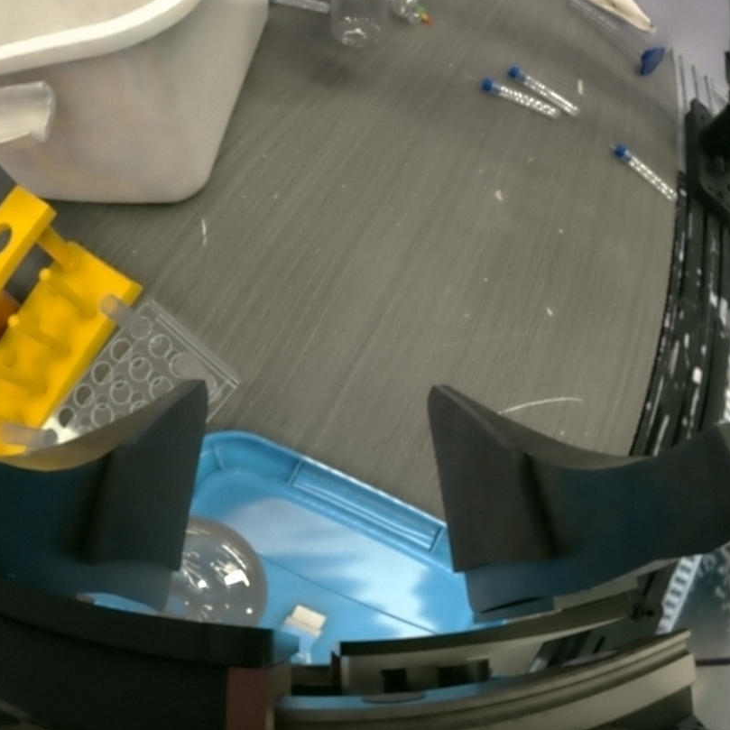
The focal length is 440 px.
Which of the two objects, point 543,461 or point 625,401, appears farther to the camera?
point 625,401

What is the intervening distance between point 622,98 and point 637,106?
0.083ft

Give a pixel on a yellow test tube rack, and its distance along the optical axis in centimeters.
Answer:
(76,281), 26.4 centimeters

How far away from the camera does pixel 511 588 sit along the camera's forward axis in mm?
89

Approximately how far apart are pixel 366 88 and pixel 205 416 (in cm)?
35.0

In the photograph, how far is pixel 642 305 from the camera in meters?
0.339

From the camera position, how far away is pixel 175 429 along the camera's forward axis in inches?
4.34

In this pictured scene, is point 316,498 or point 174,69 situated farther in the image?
point 316,498

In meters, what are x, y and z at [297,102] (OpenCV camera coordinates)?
(-0.056, -0.233, 0.338)

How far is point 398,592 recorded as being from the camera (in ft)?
0.828

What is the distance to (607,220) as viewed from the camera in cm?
35.4

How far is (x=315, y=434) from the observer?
0.279m

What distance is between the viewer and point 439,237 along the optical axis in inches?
12.72

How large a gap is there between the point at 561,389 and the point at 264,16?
0.448m

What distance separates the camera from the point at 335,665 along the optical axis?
0.282ft

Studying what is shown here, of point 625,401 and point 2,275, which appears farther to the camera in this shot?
point 625,401

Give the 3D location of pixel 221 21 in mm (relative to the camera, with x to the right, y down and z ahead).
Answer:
(-91, -230, 218)

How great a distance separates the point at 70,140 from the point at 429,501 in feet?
1.089
